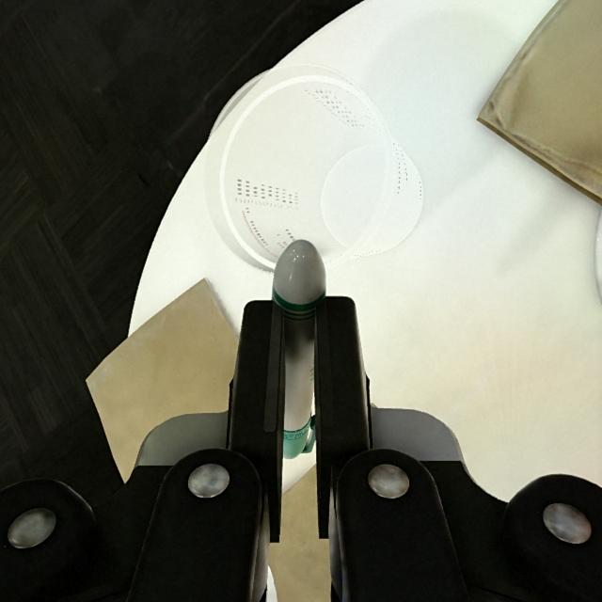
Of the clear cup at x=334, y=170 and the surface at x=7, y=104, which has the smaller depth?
The clear cup at x=334, y=170
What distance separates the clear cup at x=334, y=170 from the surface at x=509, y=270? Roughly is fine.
Approx. 12 cm
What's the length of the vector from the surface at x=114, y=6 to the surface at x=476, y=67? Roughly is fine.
Approx. 133 cm
